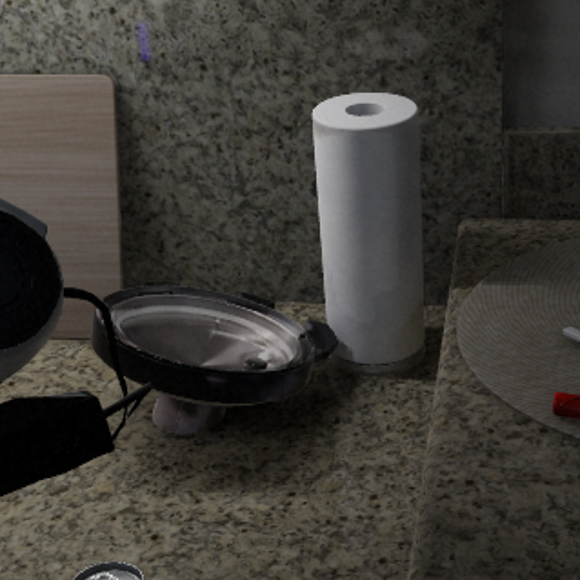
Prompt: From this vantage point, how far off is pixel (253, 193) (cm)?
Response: 151

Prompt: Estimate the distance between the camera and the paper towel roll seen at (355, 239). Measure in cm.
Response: 133

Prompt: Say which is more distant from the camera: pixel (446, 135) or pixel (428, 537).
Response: pixel (446, 135)

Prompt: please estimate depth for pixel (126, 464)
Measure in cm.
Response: 129

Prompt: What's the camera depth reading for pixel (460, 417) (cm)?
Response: 111

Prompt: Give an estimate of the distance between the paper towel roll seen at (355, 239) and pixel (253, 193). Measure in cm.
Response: 22

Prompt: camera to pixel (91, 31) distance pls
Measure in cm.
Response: 146

